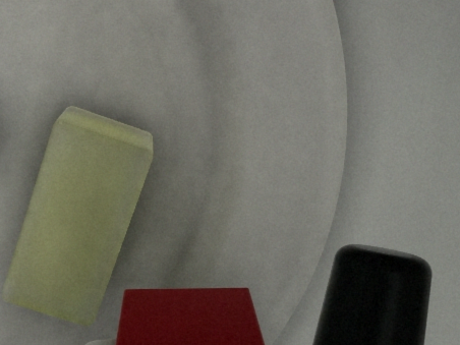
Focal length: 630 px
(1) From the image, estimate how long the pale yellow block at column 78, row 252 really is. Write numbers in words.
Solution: forty-two millimetres
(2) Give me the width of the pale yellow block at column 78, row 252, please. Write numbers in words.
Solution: twenty millimetres
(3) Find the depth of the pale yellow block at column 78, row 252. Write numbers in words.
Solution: one hundred twenty-six millimetres
